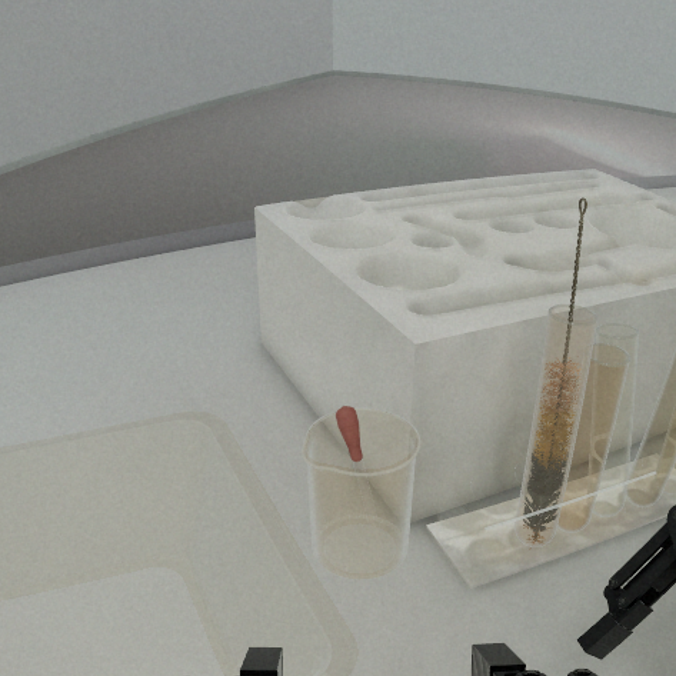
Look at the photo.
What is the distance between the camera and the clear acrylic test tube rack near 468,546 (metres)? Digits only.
0.464

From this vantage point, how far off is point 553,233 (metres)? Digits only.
0.653

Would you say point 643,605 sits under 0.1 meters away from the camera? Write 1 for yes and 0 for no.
0

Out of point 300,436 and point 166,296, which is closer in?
point 300,436

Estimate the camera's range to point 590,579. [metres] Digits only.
0.479

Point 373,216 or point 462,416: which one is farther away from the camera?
point 373,216

